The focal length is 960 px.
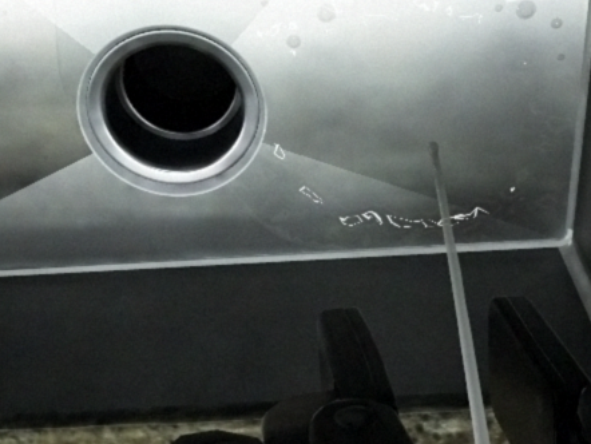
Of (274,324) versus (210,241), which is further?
(210,241)

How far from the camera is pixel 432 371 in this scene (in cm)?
55.3

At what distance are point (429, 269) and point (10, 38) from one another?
30.5 cm

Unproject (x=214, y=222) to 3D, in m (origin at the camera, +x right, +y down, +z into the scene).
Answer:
(-0.055, 0.000, 0.644)

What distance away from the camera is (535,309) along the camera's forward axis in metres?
0.164

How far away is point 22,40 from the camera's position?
57.3 centimetres

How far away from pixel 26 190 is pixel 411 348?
10.73 inches

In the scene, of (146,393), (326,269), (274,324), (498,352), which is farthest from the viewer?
(326,269)

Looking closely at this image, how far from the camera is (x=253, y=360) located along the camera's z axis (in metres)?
0.571

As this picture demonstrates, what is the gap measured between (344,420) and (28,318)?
52.8 cm

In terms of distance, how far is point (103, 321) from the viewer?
61.2 centimetres

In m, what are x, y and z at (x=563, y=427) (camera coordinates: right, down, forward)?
(0.038, 0.029, 0.136)

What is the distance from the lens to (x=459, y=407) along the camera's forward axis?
53.0cm

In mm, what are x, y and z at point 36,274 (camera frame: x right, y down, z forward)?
(-180, 37, 661)

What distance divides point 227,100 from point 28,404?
0.247 meters

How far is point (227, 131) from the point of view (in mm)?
644

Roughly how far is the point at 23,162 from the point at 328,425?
533mm

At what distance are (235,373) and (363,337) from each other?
0.415 m

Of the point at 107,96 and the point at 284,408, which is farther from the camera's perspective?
the point at 107,96

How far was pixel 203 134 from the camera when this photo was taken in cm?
66.3

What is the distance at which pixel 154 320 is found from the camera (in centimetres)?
60.9

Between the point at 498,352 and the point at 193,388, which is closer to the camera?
the point at 498,352

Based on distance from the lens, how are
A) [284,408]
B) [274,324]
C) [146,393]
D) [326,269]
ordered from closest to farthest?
[284,408] → [146,393] → [274,324] → [326,269]
